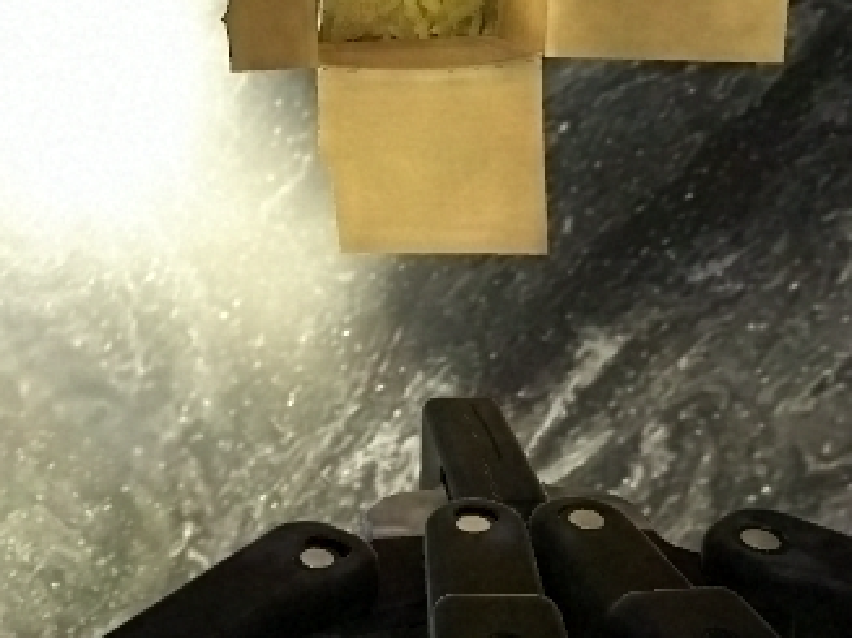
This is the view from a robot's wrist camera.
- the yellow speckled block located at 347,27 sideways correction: Left: 1.0 centimeters
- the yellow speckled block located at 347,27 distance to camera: 24.5 centimeters
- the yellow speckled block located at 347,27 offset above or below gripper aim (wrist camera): Up: 6.2 centimeters
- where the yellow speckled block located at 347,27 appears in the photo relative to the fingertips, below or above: Above
